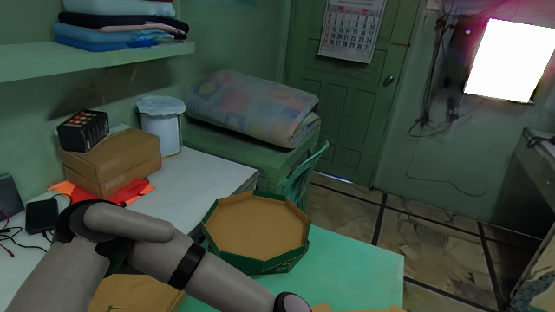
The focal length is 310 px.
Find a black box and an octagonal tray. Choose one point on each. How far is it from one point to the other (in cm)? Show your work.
Black box: pixel (69, 137), depth: about 102.6 cm
Octagonal tray: pixel (233, 237), depth: about 94.5 cm
Difference across the image: about 63.5 cm
Depth difference = 102.6 - 94.5 = 8.1 cm
Straight-line distance = sqrt(difference across the image^2 + depth difference^2) = sqrt(63.5^2 + 8.1^2) = 64.0 cm
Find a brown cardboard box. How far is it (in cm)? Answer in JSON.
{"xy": [86, 184], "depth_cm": 109.4}
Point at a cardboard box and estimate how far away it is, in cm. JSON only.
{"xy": [121, 157], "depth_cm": 108.9}
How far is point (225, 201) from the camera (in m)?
1.074
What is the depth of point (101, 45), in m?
0.921
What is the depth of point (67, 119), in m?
1.059
